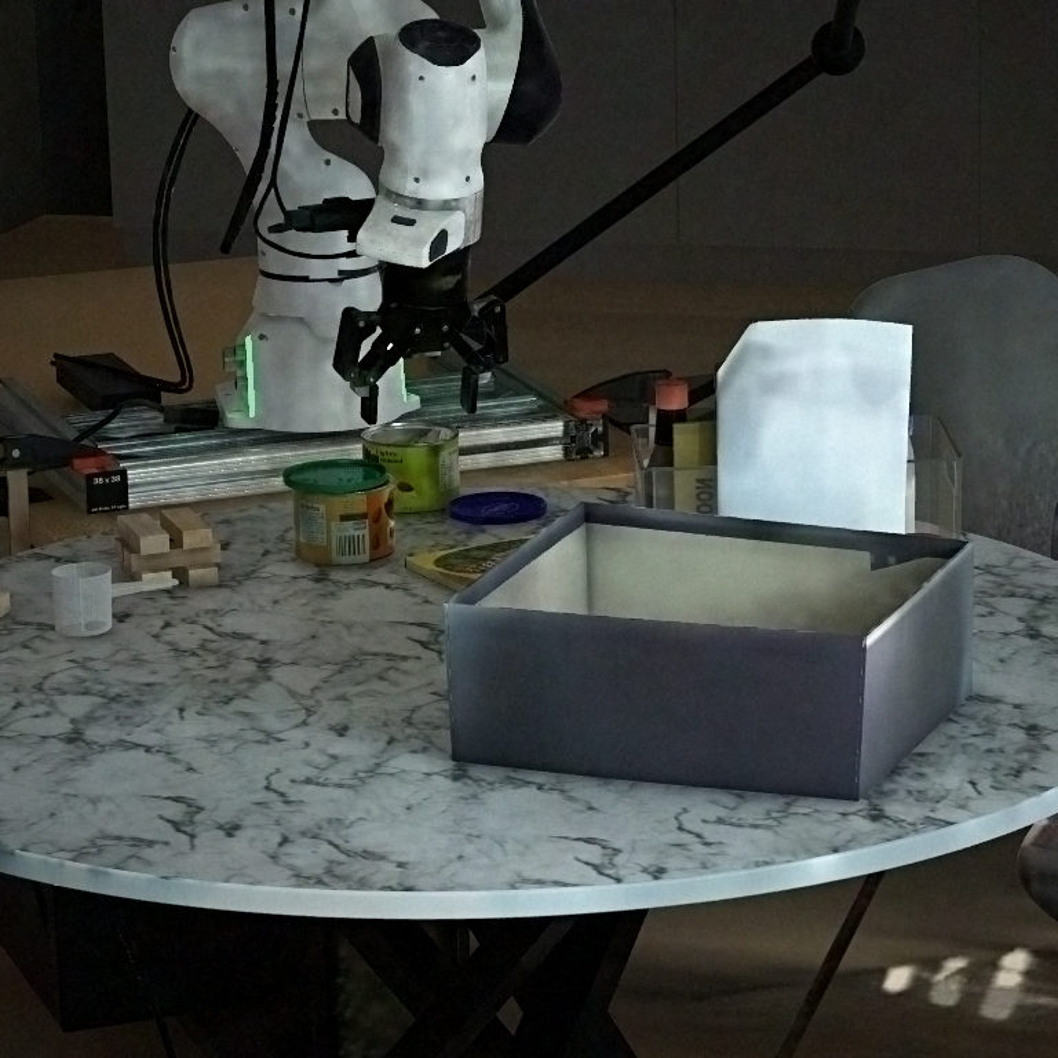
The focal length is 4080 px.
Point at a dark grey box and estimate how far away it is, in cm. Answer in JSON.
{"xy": [667, 628], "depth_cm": 275.7}
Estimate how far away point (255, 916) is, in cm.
416.5
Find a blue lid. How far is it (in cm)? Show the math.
Position in the image: (502, 503)
Edge pixels: (448, 508), (546, 508)
Apparent size = 546 − 448 = 98 px
True size ≈ 8.6 cm
Depth = focal length × true size / apparent size = 4080 × 8.6 / 98 = 358.0 cm
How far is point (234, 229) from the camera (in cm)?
362.0
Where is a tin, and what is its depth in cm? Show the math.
Position in the image: (325, 518)
Edge pixels: (293, 522), (393, 518)
Apparent size = √((393 − 293)² + (522 − 518)²) = 100 px
True size ≈ 8.3 cm
Depth = focal length × true size / apparent size = 4080 × 8.3 / 100 = 338.6 cm
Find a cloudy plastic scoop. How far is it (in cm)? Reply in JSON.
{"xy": [75, 594], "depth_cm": 316.2}
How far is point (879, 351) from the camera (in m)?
3.110
